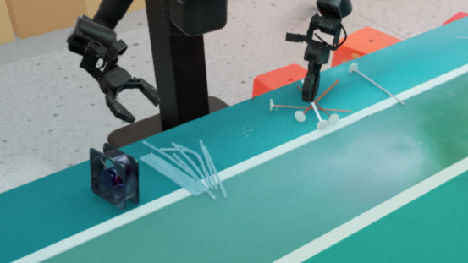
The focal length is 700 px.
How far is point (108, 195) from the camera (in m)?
2.045
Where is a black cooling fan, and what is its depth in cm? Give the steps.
Position in the image: (118, 191)
Endpoints: (113, 147), (115, 206)
Size in the image = sqrt((115 - 113)^2 + (206 - 147)^2) = 59 px
Real size: about 16.9 cm
Distance from the camera = focal length * real size / size in the image = 700 * 16.9 / 59 = 200.5 cm
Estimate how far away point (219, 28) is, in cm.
257.6
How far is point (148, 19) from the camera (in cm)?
274.2
